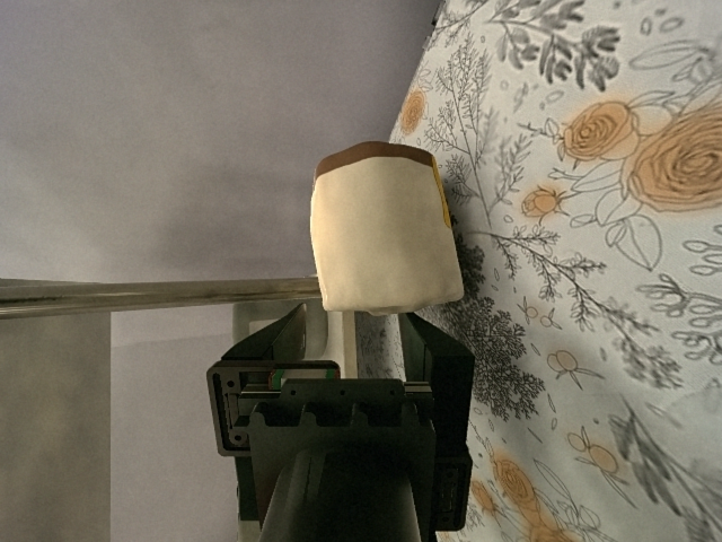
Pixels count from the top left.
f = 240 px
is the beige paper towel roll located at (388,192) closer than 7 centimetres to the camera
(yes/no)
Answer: No.
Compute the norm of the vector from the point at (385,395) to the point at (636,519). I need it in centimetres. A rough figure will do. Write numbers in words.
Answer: Fourteen centimetres.
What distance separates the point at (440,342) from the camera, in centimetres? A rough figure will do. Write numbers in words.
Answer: Thirteen centimetres.
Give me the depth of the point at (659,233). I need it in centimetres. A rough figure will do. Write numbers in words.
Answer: Eleven centimetres.
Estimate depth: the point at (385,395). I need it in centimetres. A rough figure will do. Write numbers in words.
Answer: Ten centimetres.
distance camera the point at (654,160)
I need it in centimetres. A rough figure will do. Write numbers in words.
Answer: Eleven centimetres.
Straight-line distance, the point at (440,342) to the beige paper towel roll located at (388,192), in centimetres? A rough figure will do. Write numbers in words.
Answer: Ten centimetres.
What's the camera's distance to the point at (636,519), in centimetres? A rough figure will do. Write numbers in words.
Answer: Eleven centimetres.
